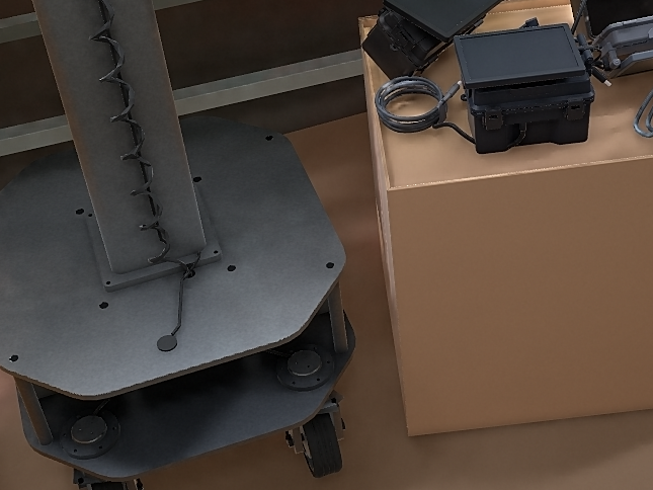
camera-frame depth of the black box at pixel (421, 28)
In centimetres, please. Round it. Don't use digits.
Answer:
one hundred eighty centimetres
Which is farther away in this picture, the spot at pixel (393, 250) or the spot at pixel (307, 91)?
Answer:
the spot at pixel (307, 91)
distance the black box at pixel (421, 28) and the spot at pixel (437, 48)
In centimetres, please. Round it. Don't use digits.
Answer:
four centimetres
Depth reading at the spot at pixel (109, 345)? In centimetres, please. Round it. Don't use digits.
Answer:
one hundred seventy centimetres
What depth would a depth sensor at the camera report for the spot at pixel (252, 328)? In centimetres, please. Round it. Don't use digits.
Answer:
one hundred seventy centimetres
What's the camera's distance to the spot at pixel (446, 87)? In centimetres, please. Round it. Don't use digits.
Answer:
one hundred eighty-seven centimetres
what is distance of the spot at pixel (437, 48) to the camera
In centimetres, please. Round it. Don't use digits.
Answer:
one hundred eighty-two centimetres
